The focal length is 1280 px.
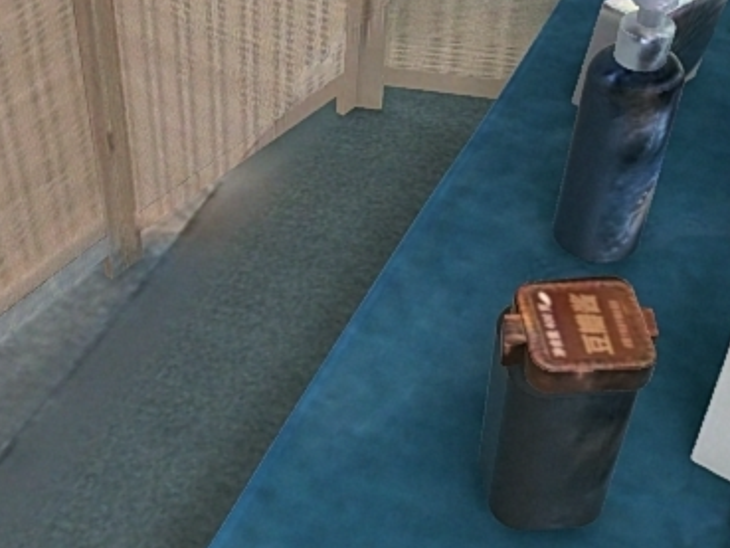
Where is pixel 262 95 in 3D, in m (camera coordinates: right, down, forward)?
(-0.151, -0.260, 1.867)

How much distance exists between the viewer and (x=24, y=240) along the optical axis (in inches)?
62.49

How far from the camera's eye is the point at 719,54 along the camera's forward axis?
3.005 feet

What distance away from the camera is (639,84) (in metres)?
0.676

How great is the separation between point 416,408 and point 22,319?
108.8 cm

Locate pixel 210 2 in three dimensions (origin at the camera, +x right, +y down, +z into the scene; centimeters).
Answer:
(-20.3, -35.4, 167.3)

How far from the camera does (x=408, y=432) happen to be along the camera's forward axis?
662 mm

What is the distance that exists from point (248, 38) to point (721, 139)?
1035mm

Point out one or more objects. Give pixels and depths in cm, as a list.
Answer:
- dark pump bottle [641,101]: 67.9 cm
- dark canister [582,327]: 55.3 cm

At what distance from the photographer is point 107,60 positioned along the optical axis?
1.566 meters

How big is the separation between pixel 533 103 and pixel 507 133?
0.124 ft

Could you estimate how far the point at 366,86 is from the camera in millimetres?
2058

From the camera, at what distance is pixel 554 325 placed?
21.79 inches

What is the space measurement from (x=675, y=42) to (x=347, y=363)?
0.311 m

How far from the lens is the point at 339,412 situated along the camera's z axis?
670 mm
